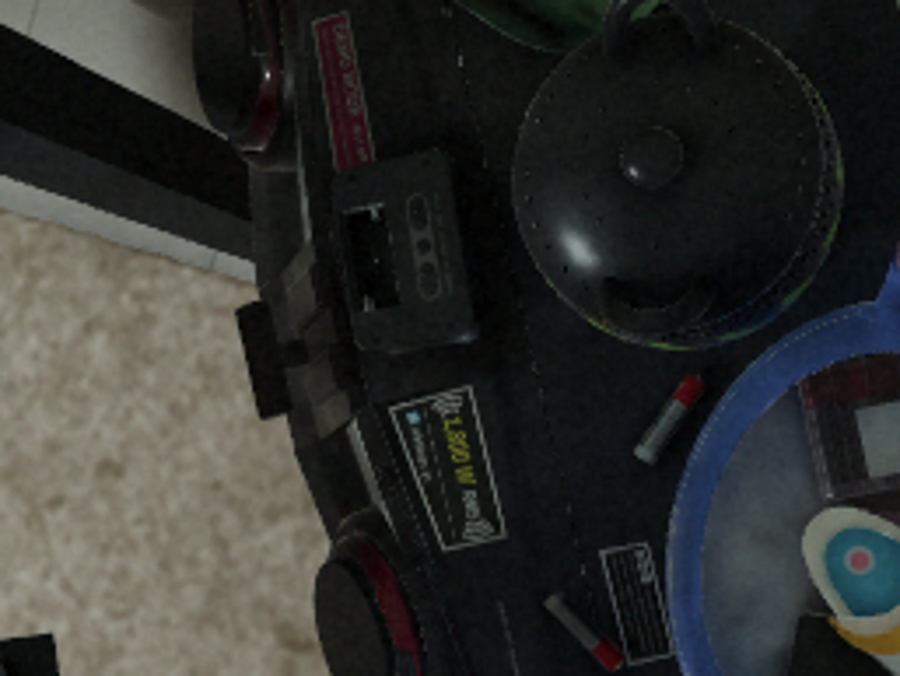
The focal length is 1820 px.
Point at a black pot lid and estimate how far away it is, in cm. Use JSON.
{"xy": [681, 180], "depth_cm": 67.0}
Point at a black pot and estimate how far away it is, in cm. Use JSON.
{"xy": [747, 320], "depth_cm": 70.1}
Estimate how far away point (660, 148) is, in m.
0.658
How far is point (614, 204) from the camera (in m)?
0.679
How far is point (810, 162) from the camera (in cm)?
67.2
